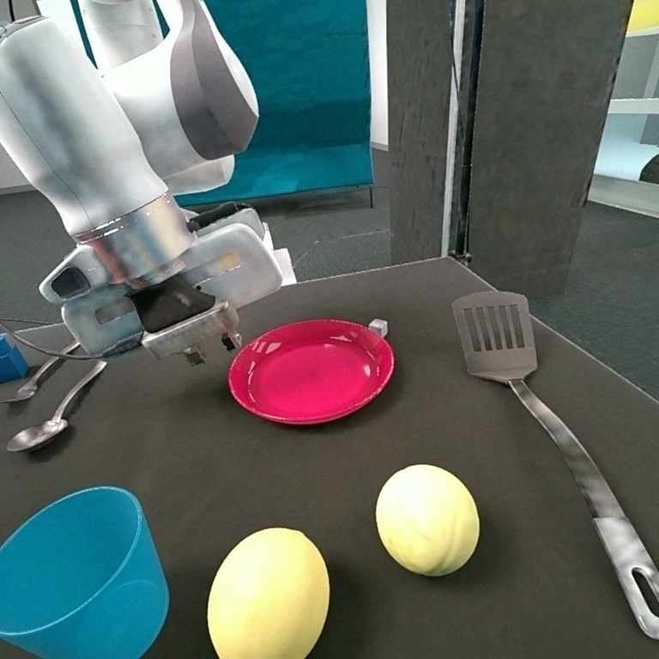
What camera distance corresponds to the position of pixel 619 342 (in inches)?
53.21

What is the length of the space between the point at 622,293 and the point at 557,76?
0.927m

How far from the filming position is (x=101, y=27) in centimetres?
57.1

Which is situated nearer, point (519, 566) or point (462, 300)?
point (519, 566)

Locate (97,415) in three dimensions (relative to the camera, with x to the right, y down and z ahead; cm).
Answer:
(-25.8, 9.6, 42.8)

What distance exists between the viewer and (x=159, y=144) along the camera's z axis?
0.340 m

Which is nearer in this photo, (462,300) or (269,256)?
(269,256)

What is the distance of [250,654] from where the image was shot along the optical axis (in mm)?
187

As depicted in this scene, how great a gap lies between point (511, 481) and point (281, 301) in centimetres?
42.5

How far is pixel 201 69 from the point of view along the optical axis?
0.309 m

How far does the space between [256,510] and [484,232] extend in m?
1.423

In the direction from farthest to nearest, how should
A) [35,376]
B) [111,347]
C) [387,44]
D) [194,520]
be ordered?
[387,44] → [35,376] → [111,347] → [194,520]

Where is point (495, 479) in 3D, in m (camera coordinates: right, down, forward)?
(0.134, 0.121, 0.310)

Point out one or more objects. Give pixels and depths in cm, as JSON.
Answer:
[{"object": "pink plate", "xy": [286, 384], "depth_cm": 43.6}, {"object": "yellow lemon", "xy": [263, 578], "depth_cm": 19.9}, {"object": "silver spoon", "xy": [40, 433], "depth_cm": 40.8}, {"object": "silver fork", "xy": [22, 392], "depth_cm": 47.6}]

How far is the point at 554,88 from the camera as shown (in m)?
1.261

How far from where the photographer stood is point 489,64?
3.887 ft

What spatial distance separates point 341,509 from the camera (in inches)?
11.84

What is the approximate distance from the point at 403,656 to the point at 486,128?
1441 millimetres
